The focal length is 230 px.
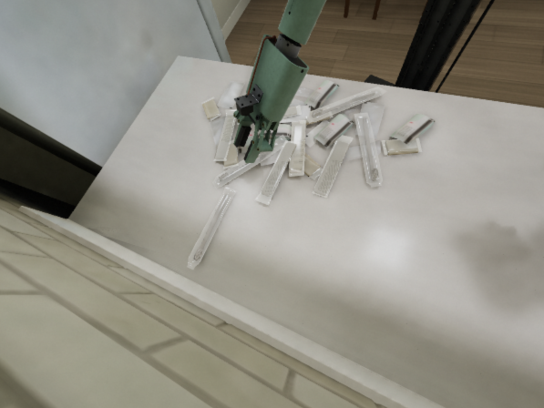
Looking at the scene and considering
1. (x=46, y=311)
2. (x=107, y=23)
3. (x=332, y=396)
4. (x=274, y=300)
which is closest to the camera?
(x=46, y=311)

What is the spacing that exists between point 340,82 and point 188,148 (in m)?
0.431

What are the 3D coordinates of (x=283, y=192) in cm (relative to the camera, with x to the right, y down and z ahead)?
(2.5, -2.4, 50.5)

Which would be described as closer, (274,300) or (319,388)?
(319,388)

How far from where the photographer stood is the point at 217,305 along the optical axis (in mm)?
355

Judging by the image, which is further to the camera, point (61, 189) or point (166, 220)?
point (61, 189)

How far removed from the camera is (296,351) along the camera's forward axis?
305mm

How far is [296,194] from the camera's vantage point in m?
0.498

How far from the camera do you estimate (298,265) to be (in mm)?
442

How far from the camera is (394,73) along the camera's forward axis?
67.77 inches

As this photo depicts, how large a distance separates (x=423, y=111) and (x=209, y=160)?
1.682 feet

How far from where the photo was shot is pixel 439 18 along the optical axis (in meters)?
0.805

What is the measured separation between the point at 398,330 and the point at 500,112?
500mm

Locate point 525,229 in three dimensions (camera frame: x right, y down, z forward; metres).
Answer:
(0.443, 0.045, 0.404)

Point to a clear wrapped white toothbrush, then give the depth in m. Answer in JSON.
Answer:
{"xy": [234, 172], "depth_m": 0.527}

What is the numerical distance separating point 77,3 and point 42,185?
1.136 meters

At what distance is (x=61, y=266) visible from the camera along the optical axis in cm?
26.3

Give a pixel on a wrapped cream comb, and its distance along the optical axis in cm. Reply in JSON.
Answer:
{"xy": [297, 161], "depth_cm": 50.7}

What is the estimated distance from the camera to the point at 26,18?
44.6 centimetres
